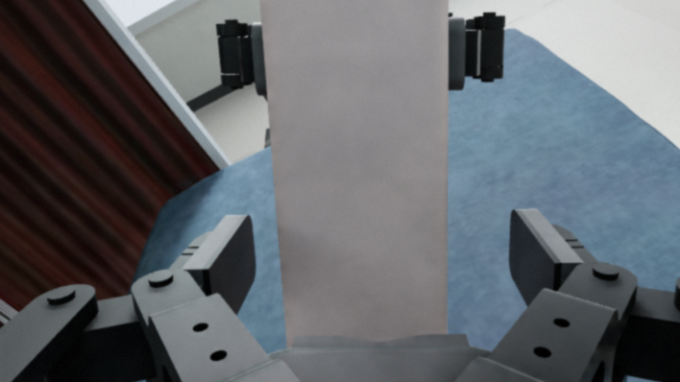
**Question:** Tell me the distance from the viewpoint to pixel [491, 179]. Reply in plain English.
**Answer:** 22.3 inches or so.

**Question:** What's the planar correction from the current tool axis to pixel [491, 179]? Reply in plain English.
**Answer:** Go 5.1 inches to the right and 4.3 inches down.

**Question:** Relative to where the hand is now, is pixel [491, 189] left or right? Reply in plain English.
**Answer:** Pixel [491, 189]? right.

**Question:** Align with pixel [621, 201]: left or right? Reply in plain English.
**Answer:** Right, judging by the image.

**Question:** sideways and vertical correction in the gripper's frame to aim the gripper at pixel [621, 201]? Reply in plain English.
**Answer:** The alignment correction needed for pixel [621, 201] in gripper coordinates is 9.1 inches to the right and 3.8 inches down.

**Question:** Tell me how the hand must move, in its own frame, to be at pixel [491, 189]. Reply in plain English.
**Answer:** In gripper coordinates, the offset from the fingertips to pixel [491, 189] is 5.0 inches to the right, 4.5 inches down and 15.3 inches forward.

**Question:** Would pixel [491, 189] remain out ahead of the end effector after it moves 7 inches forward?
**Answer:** Yes.

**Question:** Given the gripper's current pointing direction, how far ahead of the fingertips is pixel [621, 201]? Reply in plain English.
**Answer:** Pixel [621, 201]: 12.0 inches.

